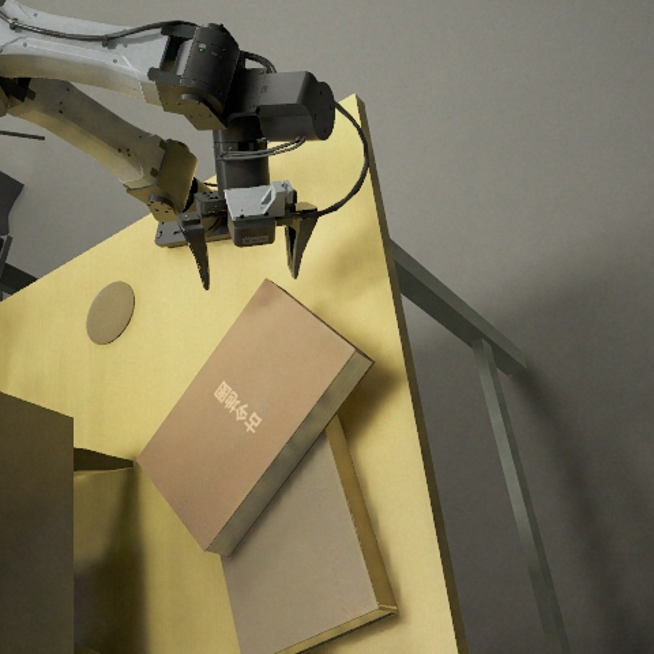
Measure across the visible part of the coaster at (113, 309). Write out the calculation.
Real size ≈ 10.2 cm
Endpoints: (92, 340), (129, 284)
Size in the image = √((129 - 92)² + (340 - 284)²) = 67 px
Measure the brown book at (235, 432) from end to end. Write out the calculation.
Real size ≈ 26.8 cm
Endpoints: (175, 513), (321, 319)
Size in the image = √((321 - 175)² + (513 - 319)²) = 243 px
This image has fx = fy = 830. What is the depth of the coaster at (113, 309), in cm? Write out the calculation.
Distance = focal length · real size / size in the image = 830 · 10.2 / 67 = 126.4 cm
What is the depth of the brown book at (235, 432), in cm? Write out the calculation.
Distance = focal length · real size / size in the image = 830 · 26.8 / 243 = 91.5 cm
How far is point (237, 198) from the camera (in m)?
0.828
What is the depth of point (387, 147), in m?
2.034
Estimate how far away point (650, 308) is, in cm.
150.2
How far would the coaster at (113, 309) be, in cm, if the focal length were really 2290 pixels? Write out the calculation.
Distance = focal length · real size / size in the image = 2290 · 10.2 / 67 = 348.6 cm
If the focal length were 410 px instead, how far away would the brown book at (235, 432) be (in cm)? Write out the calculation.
Distance = focal length · real size / size in the image = 410 · 26.8 / 243 = 45.2 cm
